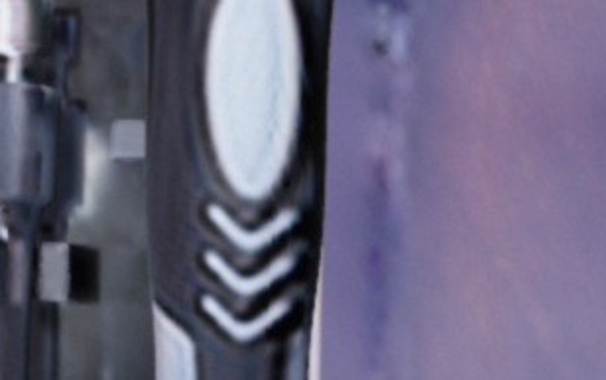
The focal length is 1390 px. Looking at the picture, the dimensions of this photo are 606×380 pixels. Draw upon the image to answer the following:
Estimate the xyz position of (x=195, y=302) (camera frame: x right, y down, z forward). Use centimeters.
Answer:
(-0.9, 0.9, 11.2)

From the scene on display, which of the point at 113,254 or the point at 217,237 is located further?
the point at 113,254

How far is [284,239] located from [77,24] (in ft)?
0.23

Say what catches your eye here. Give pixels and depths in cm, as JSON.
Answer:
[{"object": "screwdriver extension rod", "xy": [14, 115], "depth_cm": 15.4}]

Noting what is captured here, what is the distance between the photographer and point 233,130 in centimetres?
10.9

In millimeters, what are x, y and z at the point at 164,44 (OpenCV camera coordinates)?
(-11, -12, 111)

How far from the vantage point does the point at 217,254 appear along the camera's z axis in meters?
0.11

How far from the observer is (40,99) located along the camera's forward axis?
155mm

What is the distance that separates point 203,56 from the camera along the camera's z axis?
0.356 ft

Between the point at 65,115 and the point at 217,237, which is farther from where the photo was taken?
the point at 65,115

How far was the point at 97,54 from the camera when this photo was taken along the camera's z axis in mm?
173

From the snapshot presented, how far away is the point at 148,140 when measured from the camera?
0.374 feet

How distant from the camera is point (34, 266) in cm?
16.1

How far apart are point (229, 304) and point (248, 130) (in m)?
0.01

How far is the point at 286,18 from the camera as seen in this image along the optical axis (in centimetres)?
10.9

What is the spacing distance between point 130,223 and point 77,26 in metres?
0.03

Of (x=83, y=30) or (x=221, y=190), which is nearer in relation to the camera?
(x=221, y=190)
